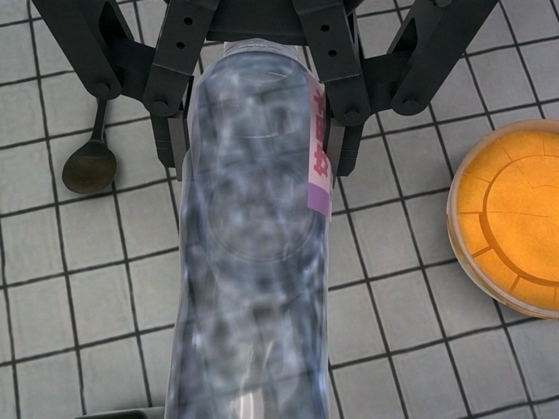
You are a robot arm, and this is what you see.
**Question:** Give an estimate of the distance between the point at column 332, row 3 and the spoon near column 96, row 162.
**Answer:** 28.1 cm

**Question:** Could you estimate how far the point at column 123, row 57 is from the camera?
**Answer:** 20.1 cm

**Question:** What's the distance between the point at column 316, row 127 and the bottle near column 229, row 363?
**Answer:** 8.8 cm

